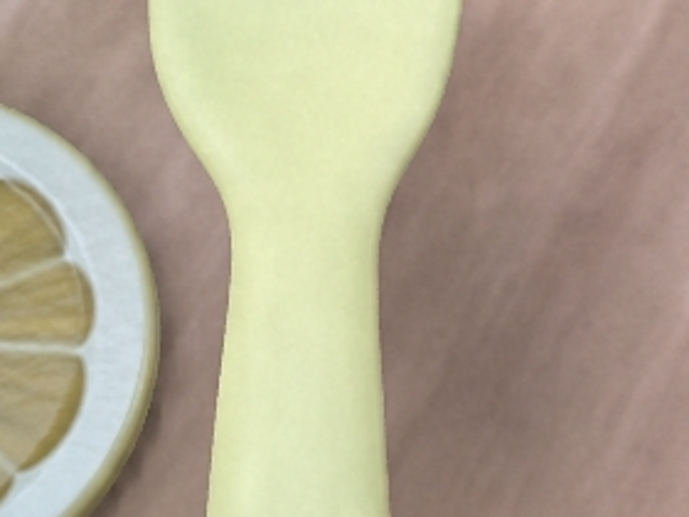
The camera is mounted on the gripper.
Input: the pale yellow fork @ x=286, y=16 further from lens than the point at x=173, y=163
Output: no
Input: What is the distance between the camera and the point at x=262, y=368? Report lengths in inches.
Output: 6.9 inches
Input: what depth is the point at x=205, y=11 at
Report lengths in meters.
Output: 0.193 meters
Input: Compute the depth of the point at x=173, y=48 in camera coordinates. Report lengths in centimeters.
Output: 19.1 centimeters
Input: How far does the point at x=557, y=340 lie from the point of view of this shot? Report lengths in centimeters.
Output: 23.2 centimeters
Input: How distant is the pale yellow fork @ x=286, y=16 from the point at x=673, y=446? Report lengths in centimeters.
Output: 6.5 centimeters
